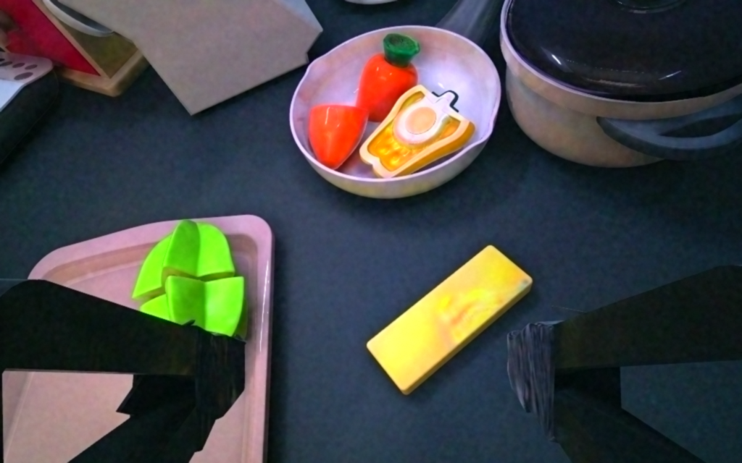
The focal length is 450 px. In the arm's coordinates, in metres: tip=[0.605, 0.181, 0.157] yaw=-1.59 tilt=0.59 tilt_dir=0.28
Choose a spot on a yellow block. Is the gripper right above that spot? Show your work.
Yellow block: pixel (419, 344)
Where the gripper would land: (413, 403)
Error right in the picture ≈ 0.005 m
Error up in the picture ≈ 0.022 m
Picture right, in the arm's axes = (cos(yaw), sin(yaw)) = (cos(-1.59), sin(-1.59)) = (-0.019, -1.000)
Picture up, in the arm's axes = (-sin(yaw), cos(yaw)) = (1.000, -0.019)
Move = error right × picture right + error up × picture up = 0.005 × (-0.019, -1.000) + 0.022 × (1.000, -0.019) = (0.022, -0.005) m
New position = tip + move = (0.605, 0.181) + (0.022, -0.005) = (0.627, 0.176) m
Distance to move = √(0.022² + (-0.005)²) = 0.023 m
Lined up (within 0.02 m)? 0.023 ≥ 0.02, so no
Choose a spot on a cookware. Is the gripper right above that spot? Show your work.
Cookware: pixel (579, 135)
Where the gripper would land: (413, 403)
Error right in the picture ≈ 0.088 m
Error up in the picture ≈ 0.112 m
Picture right, in the arm's axes = (cos(yaw), sin(yaw)) = (cos(-1.59), sin(-1.59)) = (-0.019, -1.000)
Picture up, in the arm's axes = (-sin(yaw), cos(yaw)) = (1.000, -0.019)
Move = error right × picture right + error up × picture up = 0.088 × (-0.019, -1.000) + 0.112 × (1.000, -0.019) = (0.110, -0.090) m
New position = tip + move = (0.605, 0.181) + (0.110, -0.090) = (0.715, 0.091) m
Distance to move = √(0.110² + (-0.090)²) = 0.142 m
Lined up (within 0.02 m)? 0.142 ≥ 0.02, so no
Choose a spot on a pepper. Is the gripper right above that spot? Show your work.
Pepper: pixel (430, 134)
Where the gripper would land: (413, 403)
Error right in the picture ≈ 0.019 m
Error up in the picture ≈ 0.128 m
Picture right, in the arm's axes = (cos(yaw), sin(yaw)) = (cos(-1.59), sin(-1.59)) = (-0.019, -1.000)
Picture up, in the arm's axes = (-sin(yaw), cos(yaw)) = (1.000, -0.019)
Move = error right × picture right + error up × picture up = 0.019 × (-0.019, -1.000) + 0.128 × (1.000, -0.019) = (0.128, -0.021) m
New position = tip + move = (0.605, 0.181) + (0.128, -0.021) = (0.733, 0.160) m
Distance to move = √(0.128² + (-0.021)²) = 0.130 m
Lined up (within 0.02 m)? 0.130 ≥ 0.02, so no
